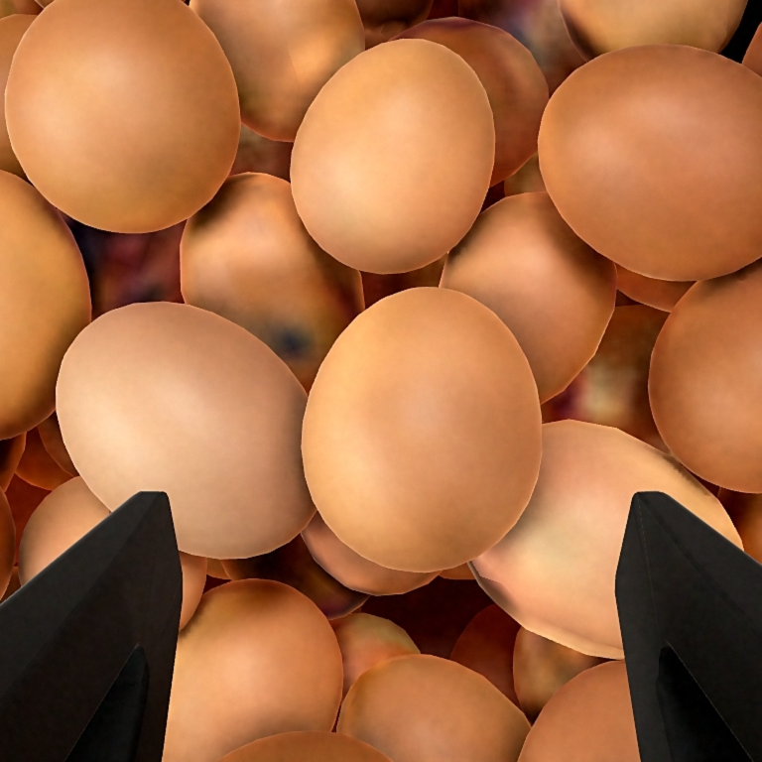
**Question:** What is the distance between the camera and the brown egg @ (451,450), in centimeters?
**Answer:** 13.2 cm

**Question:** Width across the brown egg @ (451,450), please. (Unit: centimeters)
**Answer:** 3.8 cm

